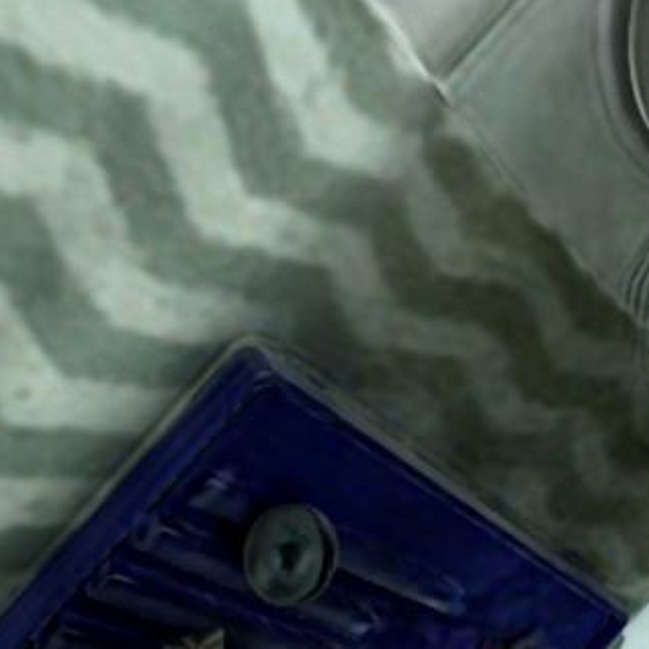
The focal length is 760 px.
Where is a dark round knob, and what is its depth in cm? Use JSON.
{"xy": [273, 568], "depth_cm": 9.9}
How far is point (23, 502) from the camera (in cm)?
9.9
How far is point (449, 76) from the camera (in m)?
0.112
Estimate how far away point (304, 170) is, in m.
0.100
